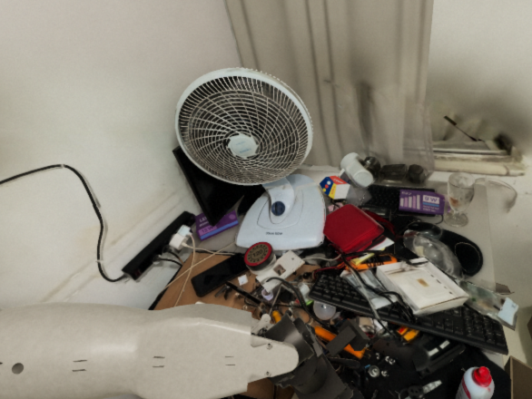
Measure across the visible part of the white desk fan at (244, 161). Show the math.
True span ≈ 29.2 cm
Endpoints: (200, 168), (309, 151)
Apparent span = √((309 - 200)² + (168 - 151)²) = 110 px
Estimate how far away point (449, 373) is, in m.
0.66
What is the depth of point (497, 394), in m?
0.62
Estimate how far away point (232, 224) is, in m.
1.08
